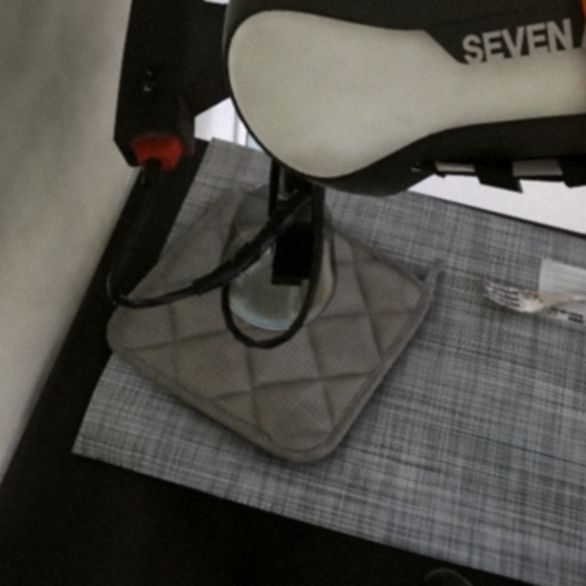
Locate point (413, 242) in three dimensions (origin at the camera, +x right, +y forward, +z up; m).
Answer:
(0.108, 0.759, 0.045)

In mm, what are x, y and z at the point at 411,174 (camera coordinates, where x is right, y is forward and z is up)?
(41, 288, 40)

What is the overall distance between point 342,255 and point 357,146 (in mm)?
442

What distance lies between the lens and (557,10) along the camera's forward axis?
0.715 ft

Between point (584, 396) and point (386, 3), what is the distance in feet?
1.699

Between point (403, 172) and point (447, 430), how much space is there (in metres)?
0.411

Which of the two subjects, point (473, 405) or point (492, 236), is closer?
point (473, 405)

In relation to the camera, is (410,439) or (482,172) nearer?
(482,172)

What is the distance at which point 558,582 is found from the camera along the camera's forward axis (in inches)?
23.73

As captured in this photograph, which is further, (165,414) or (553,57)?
(165,414)

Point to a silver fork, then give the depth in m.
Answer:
(539,304), 0.730 m

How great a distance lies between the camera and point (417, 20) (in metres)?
0.245

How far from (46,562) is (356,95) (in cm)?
44.0

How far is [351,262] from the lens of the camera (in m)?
0.725

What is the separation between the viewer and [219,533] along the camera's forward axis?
0.603 m

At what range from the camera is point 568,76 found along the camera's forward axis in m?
0.227

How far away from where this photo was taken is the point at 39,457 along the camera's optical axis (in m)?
0.621

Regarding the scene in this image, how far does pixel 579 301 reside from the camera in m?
0.740
